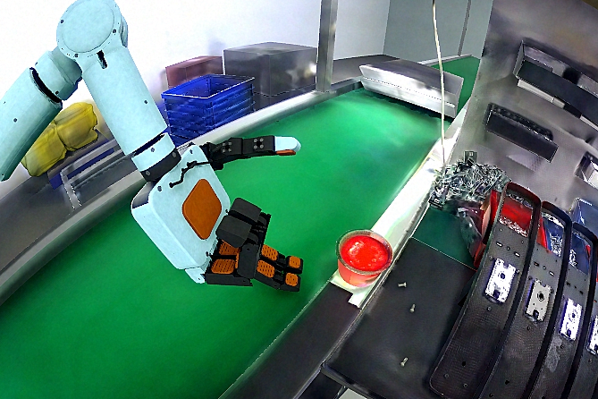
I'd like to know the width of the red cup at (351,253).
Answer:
3.0 inches.
